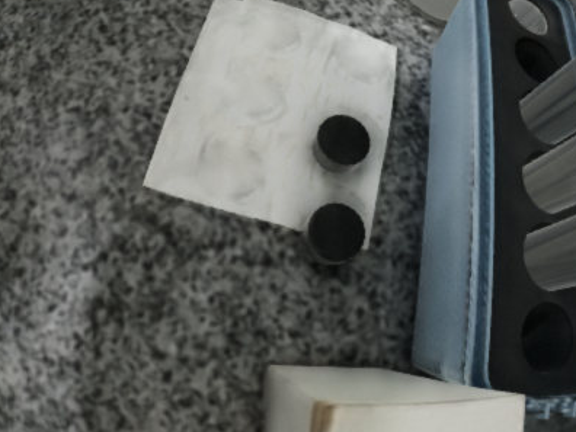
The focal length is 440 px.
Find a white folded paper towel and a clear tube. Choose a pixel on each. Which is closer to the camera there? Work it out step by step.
White folded paper towel: at (271, 86), depth ≈ 21.3 cm
Clear tube: at (575, 169), depth ≈ 13.3 cm
Compare the depths: 13.3 < 21.3
Answer: clear tube
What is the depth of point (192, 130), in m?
0.196
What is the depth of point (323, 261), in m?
0.187
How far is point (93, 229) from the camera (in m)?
0.171
